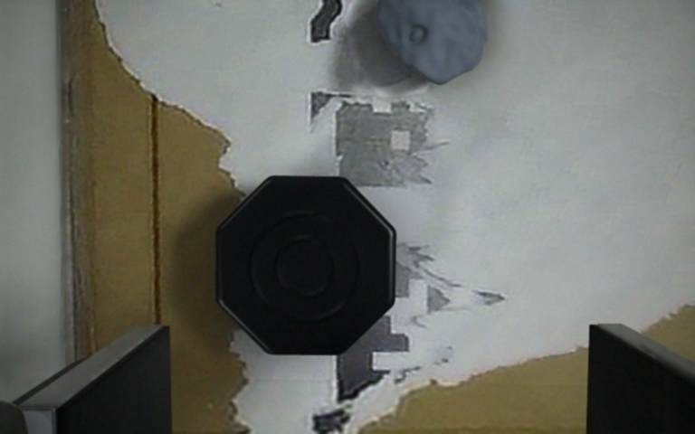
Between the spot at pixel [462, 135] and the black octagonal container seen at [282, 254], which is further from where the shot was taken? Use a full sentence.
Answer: Depth comparison of the black octagonal container seen at [282, 254] and the spot at pixel [462, 135]: the farther is the spot at pixel [462, 135].
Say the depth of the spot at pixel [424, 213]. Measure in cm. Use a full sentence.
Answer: From the viewpoint of this photo, the spot at pixel [424, 213] is 17.9 centimeters away.
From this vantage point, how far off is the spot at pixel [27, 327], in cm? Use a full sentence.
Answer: Measured from the camera, the spot at pixel [27, 327] is 18.1 centimeters away.
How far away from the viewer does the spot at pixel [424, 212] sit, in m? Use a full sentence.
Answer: The spot at pixel [424, 212] is at a depth of 0.179 meters.
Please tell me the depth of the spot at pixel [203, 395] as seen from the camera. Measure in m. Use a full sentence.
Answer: The spot at pixel [203, 395] has a depth from the camera of 0.180 meters.
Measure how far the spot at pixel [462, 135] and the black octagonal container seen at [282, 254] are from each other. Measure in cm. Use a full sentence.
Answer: Going straight from the spot at pixel [462, 135] to the black octagonal container seen at [282, 254] covers 7.2 centimeters.
